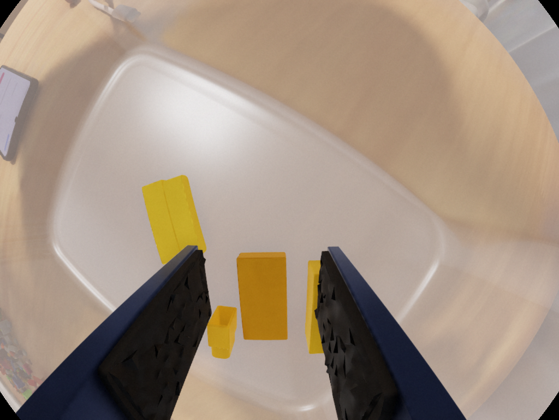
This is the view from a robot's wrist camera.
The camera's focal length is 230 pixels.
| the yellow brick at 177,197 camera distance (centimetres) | 9.3 |
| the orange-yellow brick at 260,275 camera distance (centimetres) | 9.1 |
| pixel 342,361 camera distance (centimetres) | 3.8 |
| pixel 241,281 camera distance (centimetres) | 9.1 |
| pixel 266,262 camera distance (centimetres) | 9.1 |
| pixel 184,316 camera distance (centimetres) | 5.0 |
